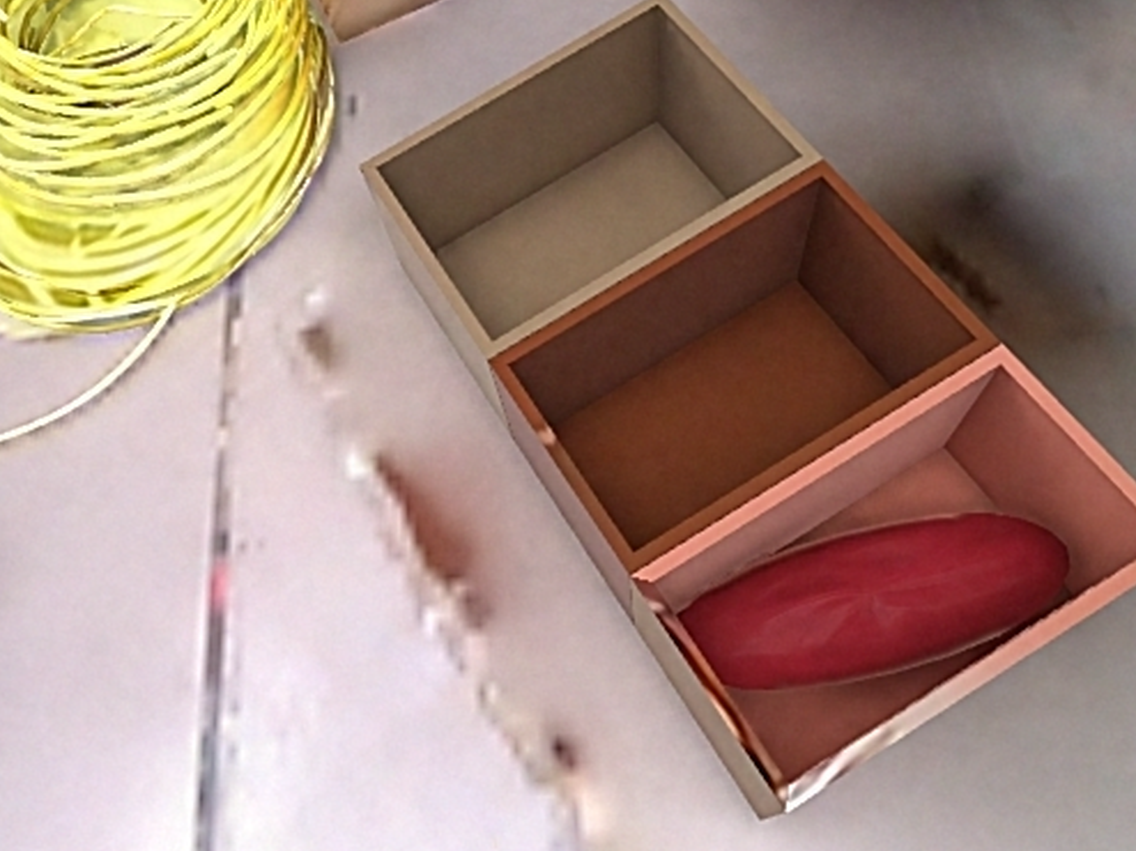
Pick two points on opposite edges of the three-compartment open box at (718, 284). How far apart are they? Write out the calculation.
Real size ≈ 33.9 cm
Edges: (563, 46), (979, 685)
Size in the image = √((979 − 563)² + (685 − 46)²) = 762 px
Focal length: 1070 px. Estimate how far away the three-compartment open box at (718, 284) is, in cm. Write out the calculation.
Depth = focal length × real size / size in the image = 1070 × 33.9 / 762 = 47.6 cm
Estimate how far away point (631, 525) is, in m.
0.497
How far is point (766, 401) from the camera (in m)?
0.511
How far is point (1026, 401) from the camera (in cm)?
40.3
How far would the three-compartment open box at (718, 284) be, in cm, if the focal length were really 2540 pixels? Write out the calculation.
Depth = focal length × real size / size in the image = 2540 × 33.9 / 762 = 113.0 cm
